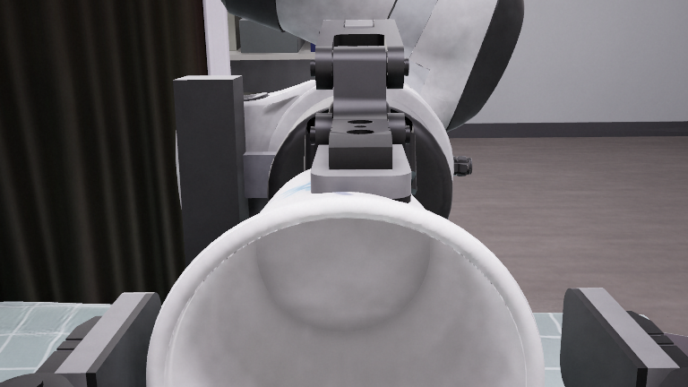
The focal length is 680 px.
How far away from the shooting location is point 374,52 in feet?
0.604

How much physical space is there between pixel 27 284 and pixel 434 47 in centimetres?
65.0

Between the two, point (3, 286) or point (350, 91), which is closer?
point (350, 91)

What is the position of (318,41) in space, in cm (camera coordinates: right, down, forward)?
(-0.7, -4.3, 19.4)

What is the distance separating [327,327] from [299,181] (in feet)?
0.172

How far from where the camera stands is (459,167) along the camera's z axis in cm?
32.5

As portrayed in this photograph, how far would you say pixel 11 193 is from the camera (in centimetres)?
77.7

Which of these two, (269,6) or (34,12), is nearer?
(269,6)

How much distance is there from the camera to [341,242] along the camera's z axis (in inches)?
7.89

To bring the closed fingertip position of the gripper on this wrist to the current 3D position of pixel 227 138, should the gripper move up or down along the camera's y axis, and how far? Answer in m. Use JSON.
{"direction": "up", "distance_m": 0.052}

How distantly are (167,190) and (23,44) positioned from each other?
247 millimetres

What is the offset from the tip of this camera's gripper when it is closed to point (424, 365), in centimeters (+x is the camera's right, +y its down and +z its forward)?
(1.7, 1.6, 2.5)

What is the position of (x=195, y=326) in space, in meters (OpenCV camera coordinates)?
(-0.031, 0.028, 0.142)

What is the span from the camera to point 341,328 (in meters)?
0.207

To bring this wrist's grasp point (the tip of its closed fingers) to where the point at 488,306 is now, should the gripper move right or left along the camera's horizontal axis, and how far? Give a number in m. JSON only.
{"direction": "right", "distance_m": 0.027}

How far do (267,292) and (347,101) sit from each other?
62mm

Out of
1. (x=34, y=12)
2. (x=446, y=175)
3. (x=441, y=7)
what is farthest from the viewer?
(x=34, y=12)

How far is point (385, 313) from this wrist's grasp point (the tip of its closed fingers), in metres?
0.055

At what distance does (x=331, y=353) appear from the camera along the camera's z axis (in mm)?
196

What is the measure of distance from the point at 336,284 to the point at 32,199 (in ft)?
2.259

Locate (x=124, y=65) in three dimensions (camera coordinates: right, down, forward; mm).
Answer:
(-261, -152, 815)

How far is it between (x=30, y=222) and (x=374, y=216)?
2.541 feet

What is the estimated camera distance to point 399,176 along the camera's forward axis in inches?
5.70

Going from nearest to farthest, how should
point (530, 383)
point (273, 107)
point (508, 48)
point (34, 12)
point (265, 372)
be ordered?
point (530, 383) → point (265, 372) → point (273, 107) → point (508, 48) → point (34, 12)

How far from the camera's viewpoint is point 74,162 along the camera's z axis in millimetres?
810

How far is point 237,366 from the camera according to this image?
0.165m

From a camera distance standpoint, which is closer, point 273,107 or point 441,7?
point 273,107
